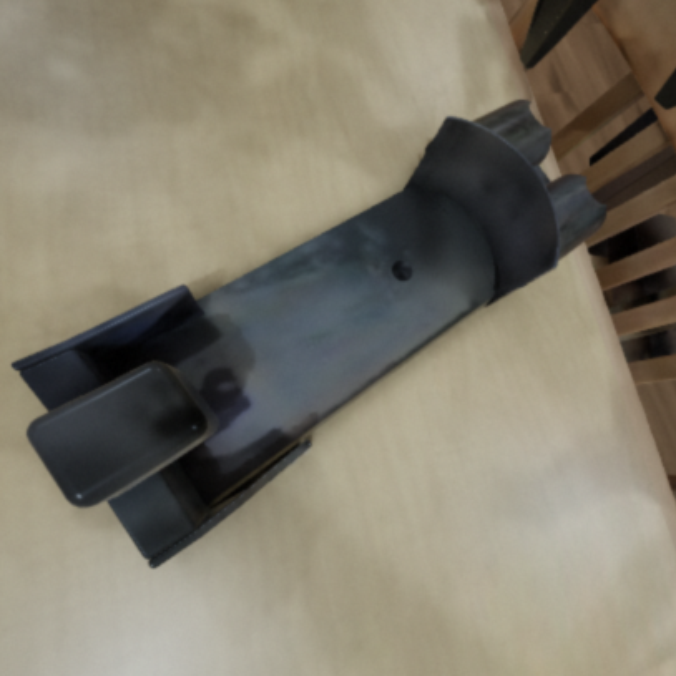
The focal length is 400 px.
Need depth of the point at <595, 382> from the camera. A rough figure will do.
Approximately 27cm
Need depth of the point at <200, 57> from the camera. A rough figure will do.
Approximately 27cm
Need depth of the point at <469, 148> from the camera. A rough figure will do.
Approximately 23cm
Need depth of the point at <75, 62> from the camera. A rough figure will do.
Approximately 26cm
Need depth of the point at <543, 648> from the camera. A rough figure will do.
Approximately 23cm
Need depth of the point at <538, 459> from the camera. A rough figure will do.
Approximately 25cm
